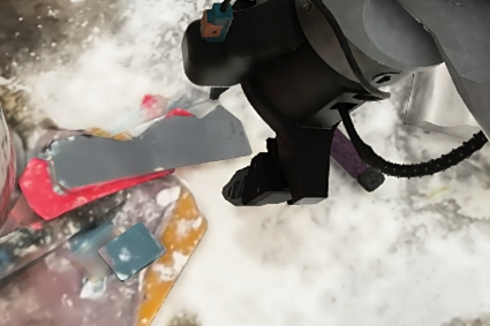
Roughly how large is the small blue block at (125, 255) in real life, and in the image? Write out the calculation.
Physical size ≈ 4.1 cm
Endpoints: (109, 267), (154, 236)
Size in the image = √((154 − 109)² + (267 − 236)²) = 55 px
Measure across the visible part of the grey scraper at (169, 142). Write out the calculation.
Physical size ≈ 15.6 cm
Endpoints: (55, 167), (244, 127)
Size in the image = √((244 − 55)² + (167 − 127)²) = 193 px
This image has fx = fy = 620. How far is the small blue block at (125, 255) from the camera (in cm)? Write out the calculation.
Depth = focal length × physical size / size in the image = 620 × 4.1 / 55 = 46.2 cm
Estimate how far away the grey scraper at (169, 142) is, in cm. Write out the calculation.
Depth = focal length × physical size / size in the image = 620 × 15.6 / 193 = 50.1 cm
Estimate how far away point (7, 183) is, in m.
0.478
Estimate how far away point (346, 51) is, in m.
0.245
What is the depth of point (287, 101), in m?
0.339
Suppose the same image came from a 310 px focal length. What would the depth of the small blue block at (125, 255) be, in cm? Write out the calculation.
Depth = focal length × physical size / size in the image = 310 × 4.1 / 55 = 23.1 cm
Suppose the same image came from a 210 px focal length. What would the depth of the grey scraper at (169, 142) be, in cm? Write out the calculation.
Depth = focal length × physical size / size in the image = 210 × 15.6 / 193 = 17.0 cm
